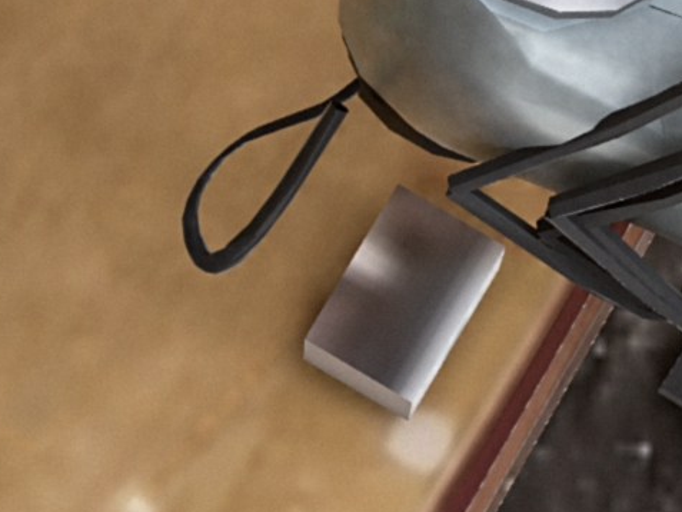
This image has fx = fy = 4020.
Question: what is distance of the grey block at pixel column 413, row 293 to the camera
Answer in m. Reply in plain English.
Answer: About 1.125 m from the camera.

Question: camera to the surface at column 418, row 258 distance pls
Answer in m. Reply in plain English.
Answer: 1.126 m from the camera.

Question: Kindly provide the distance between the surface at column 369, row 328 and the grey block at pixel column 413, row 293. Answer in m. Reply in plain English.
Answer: It's about 0.016 m.

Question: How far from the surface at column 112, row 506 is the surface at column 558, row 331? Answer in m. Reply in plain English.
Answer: Best guess: 0.138 m.

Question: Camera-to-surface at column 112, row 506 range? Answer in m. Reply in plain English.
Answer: Maybe 1.155 m.

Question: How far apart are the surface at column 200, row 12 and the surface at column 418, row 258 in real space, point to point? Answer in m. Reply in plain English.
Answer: 0.106 m or so.

